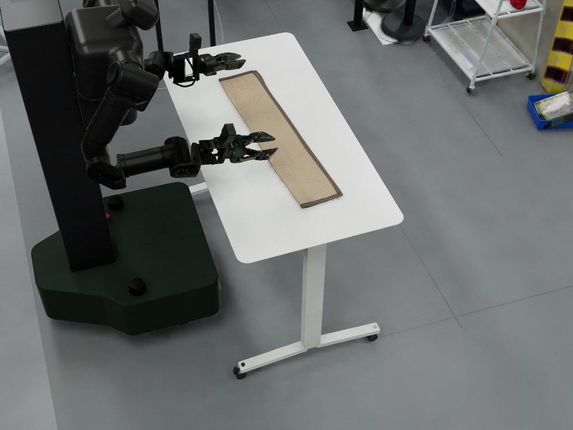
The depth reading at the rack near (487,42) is 4.45 metres.
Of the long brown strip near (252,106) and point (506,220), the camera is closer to the long brown strip near (252,106).
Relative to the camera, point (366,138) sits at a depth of 4.41 metres.
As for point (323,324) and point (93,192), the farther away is point (323,324).
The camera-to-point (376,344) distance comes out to 3.52 metres.
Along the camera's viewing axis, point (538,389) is 3.37 metres out.
